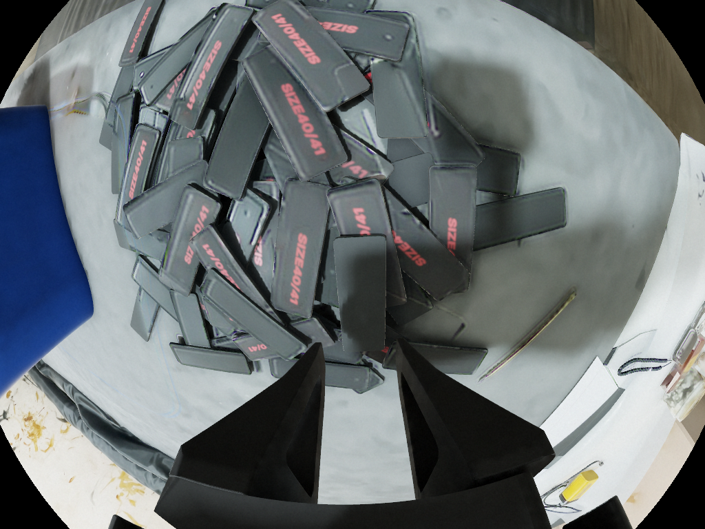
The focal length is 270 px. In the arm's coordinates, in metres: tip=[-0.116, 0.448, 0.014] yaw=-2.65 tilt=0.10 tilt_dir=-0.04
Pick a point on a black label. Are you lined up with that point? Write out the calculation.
Black label: at (363, 324)
Where the gripper would land: (362, 319)
Offset right in the picture ≈ 0.000 m
Offset up in the picture ≈ -0.004 m
Picture right, in the arm's axes = (cos(yaw), sin(yaw)) = (cos(-2.65), sin(-2.65)) = (-0.882, -0.472)
Picture up, in the arm's axes = (-sin(yaw), cos(yaw)) = (0.472, -0.882)
Move = offset right * picture right + offset up * picture up = 0.000 * (-0.882, -0.472) + (-0.004) * (0.472, -0.882) = (-0.002, 0.004) m
Target = tip + move = (-0.116, 0.448) + (-0.002, 0.004) = (-0.118, 0.452) m
Distance to move = sqrt((-0.002)^2 + 0.004^2) = 0.004 m
Lined up (within 0.02 m)? 0.004 < 0.02, so yes
